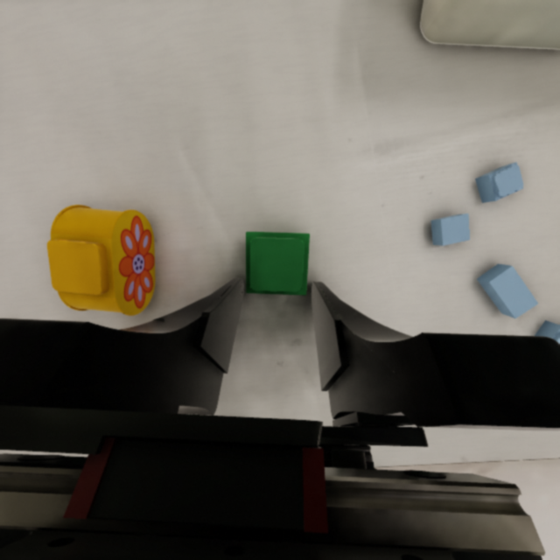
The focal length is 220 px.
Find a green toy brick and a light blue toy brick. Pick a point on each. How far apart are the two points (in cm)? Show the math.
Green toy brick: at (276, 275), depth ≈ 11.1 cm
Light blue toy brick: at (510, 292), depth ≈ 14.0 cm
Difference across the image ≈ 14.7 cm
Depth difference = 14.0 - 11.1 = 2.9 cm
Distance = √(difference across the image² + depth difference²) = √(14.7² + 2.9²) = 15.0 cm
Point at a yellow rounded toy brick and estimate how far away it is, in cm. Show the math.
Location: (115, 255)
Edges: (96, 310), (106, 210)
Apparent size = √((106 - 96)² + (310 - 210)²) = 100 px
Actual size ≈ 5.7 cm
Distance = focal length · actual size / apparent size = 220 · 5.7 / 100 = 12.5 cm
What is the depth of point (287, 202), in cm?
14.5
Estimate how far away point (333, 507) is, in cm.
2.9
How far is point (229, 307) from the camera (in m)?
0.119
